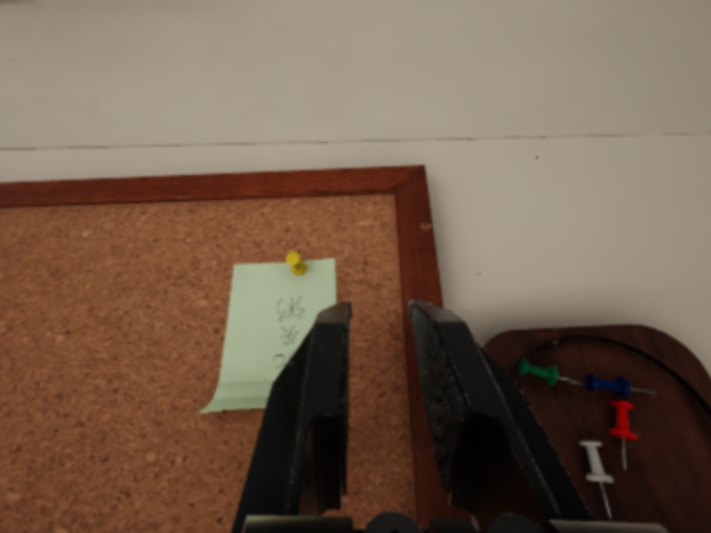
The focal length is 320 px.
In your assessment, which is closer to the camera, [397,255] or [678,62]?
[397,255]

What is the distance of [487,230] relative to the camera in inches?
7.16

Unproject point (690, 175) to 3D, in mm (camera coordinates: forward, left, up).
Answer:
(193, -195, 53)

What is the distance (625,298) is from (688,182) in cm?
9.3

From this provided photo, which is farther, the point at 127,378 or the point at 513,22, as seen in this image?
the point at 513,22

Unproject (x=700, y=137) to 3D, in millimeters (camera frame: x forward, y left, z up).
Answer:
(207, -214, 80)

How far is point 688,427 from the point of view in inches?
4.95

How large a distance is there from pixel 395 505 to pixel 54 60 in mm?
424

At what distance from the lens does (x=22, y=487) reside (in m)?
0.121

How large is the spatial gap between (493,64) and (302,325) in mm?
245

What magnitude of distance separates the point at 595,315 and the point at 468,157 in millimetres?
114

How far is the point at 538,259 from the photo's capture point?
173mm

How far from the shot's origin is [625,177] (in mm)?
195

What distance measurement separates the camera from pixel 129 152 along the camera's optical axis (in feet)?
0.729

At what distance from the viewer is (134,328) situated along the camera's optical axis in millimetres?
148

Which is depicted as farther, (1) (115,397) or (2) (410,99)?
(2) (410,99)

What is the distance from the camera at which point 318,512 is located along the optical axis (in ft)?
0.209
